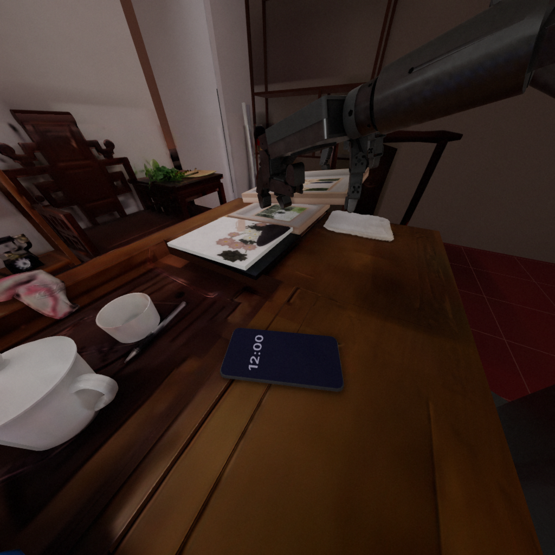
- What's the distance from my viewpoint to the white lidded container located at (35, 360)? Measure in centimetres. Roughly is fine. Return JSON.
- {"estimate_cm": 17}
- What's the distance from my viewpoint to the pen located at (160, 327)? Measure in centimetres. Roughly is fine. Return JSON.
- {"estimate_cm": 33}
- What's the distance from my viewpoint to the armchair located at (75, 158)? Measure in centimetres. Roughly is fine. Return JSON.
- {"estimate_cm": 99}
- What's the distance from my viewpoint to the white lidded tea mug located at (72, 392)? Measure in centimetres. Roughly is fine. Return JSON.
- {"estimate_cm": 19}
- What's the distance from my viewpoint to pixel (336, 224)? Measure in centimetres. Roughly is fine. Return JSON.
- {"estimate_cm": 55}
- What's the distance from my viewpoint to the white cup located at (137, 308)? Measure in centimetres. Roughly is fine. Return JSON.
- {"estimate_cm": 35}
